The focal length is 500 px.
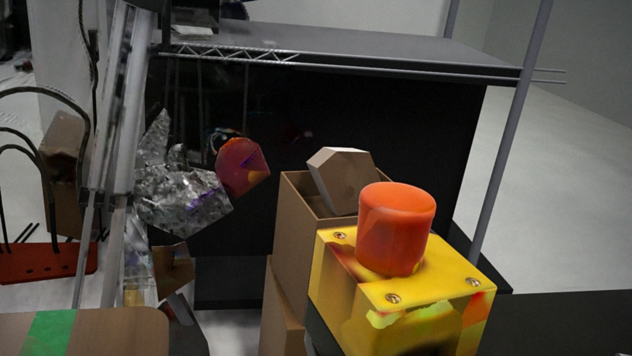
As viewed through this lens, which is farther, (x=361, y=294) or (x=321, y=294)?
(x=321, y=294)

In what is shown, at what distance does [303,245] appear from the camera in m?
0.909

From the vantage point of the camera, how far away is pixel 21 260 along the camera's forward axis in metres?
1.465

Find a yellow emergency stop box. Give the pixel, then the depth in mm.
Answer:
(386, 282), 237 mm

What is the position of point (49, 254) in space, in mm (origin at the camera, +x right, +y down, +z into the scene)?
(-801, 231, 1506)

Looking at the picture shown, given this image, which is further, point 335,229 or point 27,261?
point 27,261

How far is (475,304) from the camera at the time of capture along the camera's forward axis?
241 millimetres

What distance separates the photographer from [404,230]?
0.230m

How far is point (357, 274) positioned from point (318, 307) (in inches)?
1.88

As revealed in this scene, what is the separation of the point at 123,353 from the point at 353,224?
0.606 m

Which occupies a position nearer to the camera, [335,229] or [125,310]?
[335,229]

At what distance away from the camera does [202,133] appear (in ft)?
3.447

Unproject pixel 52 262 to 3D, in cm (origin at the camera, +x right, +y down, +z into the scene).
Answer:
(-77.7, 24.8, 147.5)

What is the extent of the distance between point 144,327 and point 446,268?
192mm

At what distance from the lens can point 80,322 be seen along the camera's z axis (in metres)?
0.315

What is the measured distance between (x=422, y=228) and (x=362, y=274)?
3.6cm

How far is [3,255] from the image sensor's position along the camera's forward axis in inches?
58.17

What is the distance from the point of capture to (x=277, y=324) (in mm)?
1017
